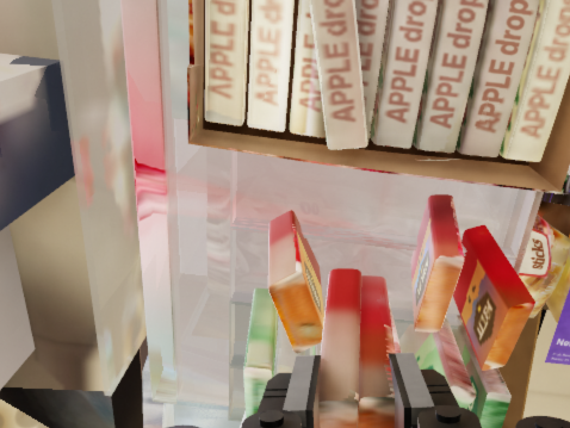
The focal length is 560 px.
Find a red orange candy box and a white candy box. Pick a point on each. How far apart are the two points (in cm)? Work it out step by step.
Red orange candy box: pixel (297, 256), depth ≈ 22.8 cm
White candy box: pixel (228, 59), depth ≈ 22.8 cm
Difference across the image ≈ 8.5 cm
Depth difference = 22.8 − 22.8 = 0.0 cm
Straight-line distance = √(difference across the image² + depth difference²) = √(8.5² + 0.0²) = 8.5 cm
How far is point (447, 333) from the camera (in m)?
0.280
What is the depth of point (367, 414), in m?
0.143
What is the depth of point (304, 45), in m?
0.225
